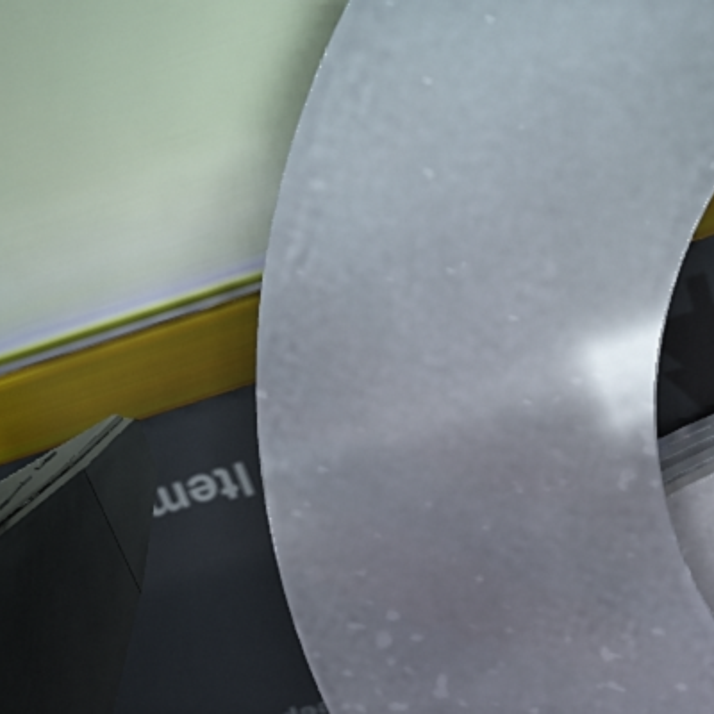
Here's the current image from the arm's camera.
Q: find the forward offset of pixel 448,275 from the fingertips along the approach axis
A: Roughly 23 millimetres.
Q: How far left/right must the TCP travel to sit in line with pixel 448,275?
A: Left: 3 millimetres.
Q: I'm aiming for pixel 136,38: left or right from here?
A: Left.
